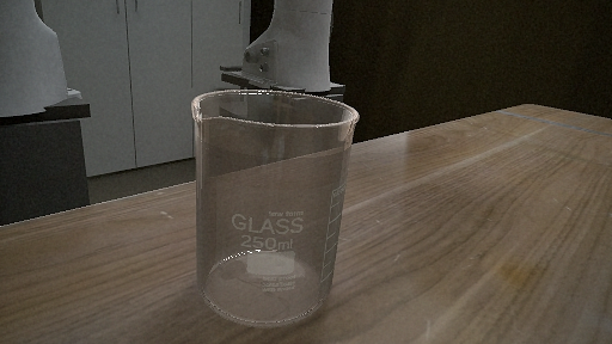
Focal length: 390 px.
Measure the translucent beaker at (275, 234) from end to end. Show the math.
Physical size: about 11.5 cm
Edges: (275, 90), (275, 326)
Apparent size = 326 - 90 = 236 px
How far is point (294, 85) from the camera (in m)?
0.729
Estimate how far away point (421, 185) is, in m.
0.359
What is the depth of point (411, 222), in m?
0.287
